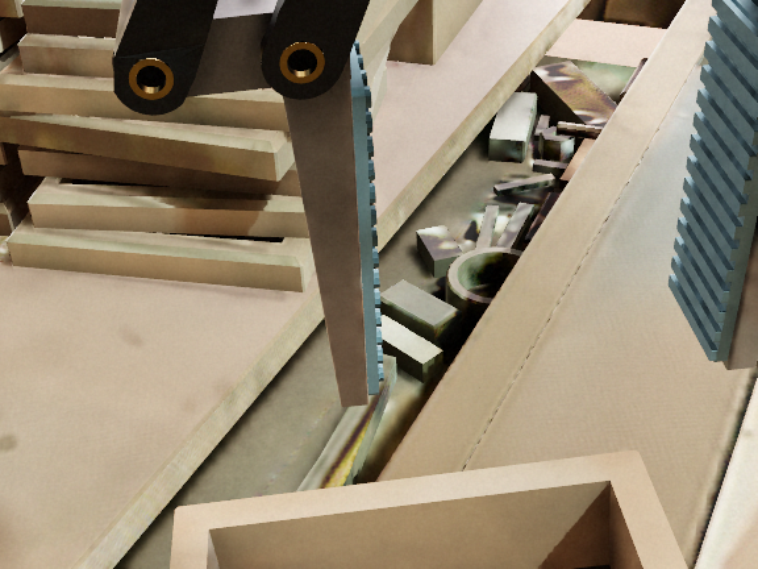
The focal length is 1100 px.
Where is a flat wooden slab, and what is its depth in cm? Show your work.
Location: (191, 152)
Opposite edges: (140, 161), (146, 121)
Size in the image = √((146 − 140)² + (161 − 121)²) = 40 px
Actual size ≈ 1.7 cm
Distance = focal length × actual size ÷ size in the image = 1100 × 1.7 ÷ 40 = 46.8 cm
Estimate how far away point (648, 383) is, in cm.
39.0
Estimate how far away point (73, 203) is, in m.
0.455
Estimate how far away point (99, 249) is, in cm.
45.3
